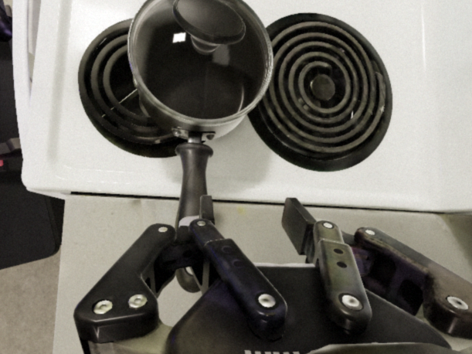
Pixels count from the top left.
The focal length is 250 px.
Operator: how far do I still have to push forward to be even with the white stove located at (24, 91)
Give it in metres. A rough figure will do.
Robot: 0.24 metres
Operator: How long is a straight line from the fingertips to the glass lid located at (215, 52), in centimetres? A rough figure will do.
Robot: 16 centimetres
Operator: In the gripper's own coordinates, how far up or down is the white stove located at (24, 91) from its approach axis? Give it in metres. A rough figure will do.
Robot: Up: 0.07 metres
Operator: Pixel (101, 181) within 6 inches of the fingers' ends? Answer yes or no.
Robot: No
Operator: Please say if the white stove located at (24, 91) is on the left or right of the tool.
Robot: Left
